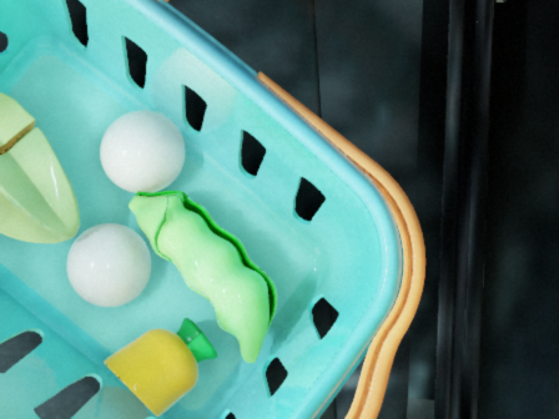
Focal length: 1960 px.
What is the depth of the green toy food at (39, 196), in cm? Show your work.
True size: about 5.1 cm
Endpoints: (39, 129), (39, 243)
Size in pixels = 243 - 129 = 114 px
Distance = focal length * true size / size in pixels = 1960 * 5.1 / 114 = 87.7 cm
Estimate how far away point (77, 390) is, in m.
0.899
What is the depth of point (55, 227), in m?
0.870
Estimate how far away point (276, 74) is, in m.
0.907
